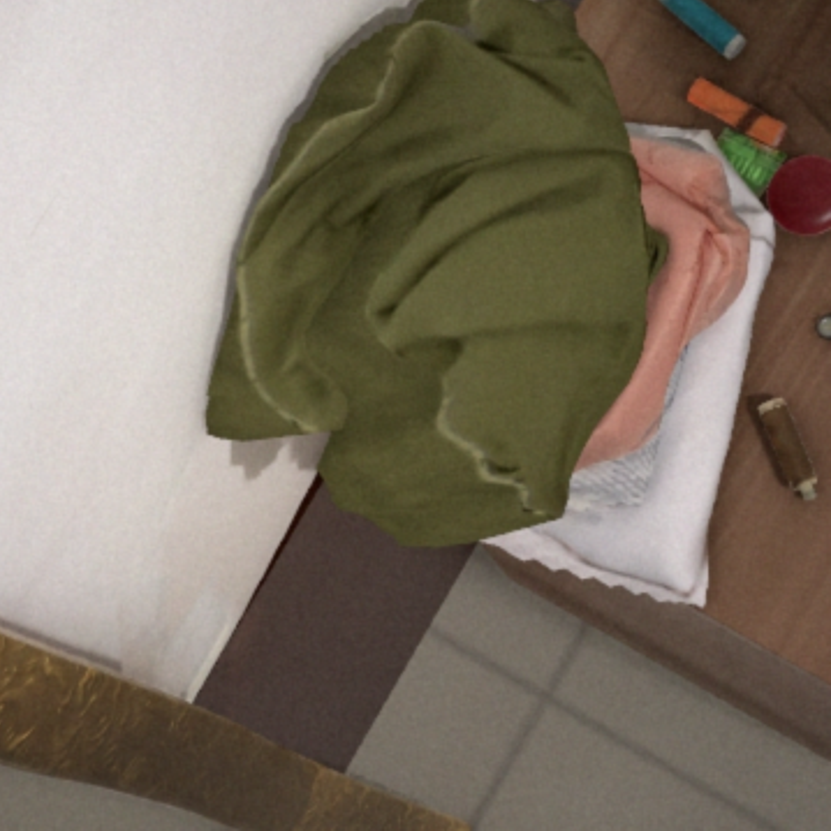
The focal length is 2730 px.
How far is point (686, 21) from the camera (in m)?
1.596
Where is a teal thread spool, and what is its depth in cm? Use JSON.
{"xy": [709, 28], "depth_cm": 158.8}
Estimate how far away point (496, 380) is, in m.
1.382
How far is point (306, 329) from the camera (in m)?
1.417
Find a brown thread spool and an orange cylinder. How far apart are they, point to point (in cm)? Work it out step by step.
Brown thread spool: at (785, 440), depth ≈ 153.5 cm
Orange cylinder: at (716, 105), depth ≈ 157.9 cm
Difference across the image ≈ 19.6 cm
Depth difference = 157.9 - 153.5 = 4.4 cm
Total distance = √(difference across the image² + depth difference²) = √(19.6² + 4.4²) = 20.1 cm
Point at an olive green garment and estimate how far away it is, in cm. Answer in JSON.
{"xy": [434, 244], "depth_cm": 137.8}
